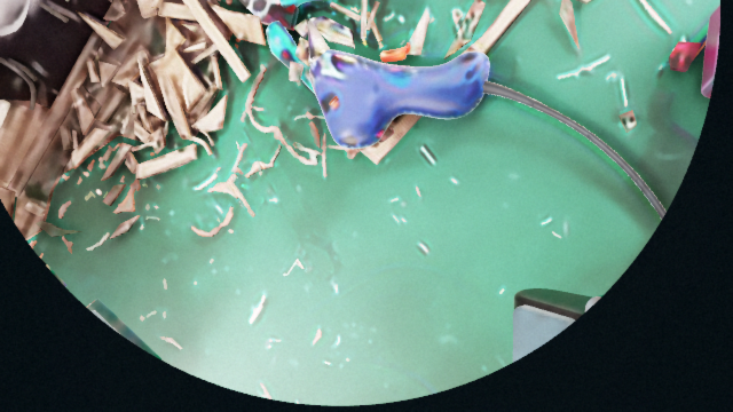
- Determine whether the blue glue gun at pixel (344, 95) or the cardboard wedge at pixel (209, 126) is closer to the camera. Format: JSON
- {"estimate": "blue glue gun"}
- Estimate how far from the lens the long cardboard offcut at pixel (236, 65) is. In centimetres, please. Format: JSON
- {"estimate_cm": 36.6}
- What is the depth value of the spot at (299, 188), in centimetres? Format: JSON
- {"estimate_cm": 34.6}
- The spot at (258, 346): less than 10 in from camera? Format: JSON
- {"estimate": false}
